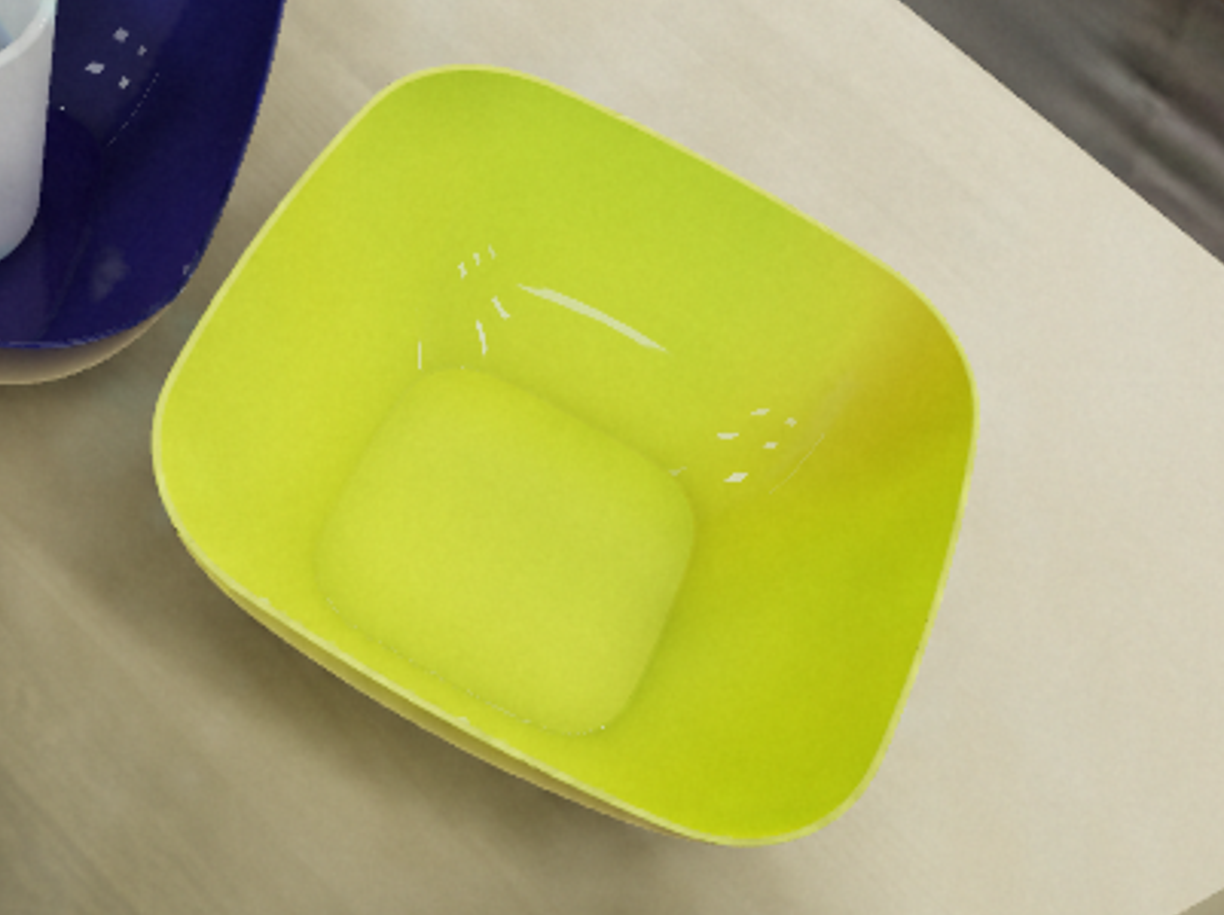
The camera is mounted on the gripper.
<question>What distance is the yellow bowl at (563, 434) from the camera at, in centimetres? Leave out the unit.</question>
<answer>45</answer>
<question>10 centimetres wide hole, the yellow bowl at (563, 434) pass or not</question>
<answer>no</answer>
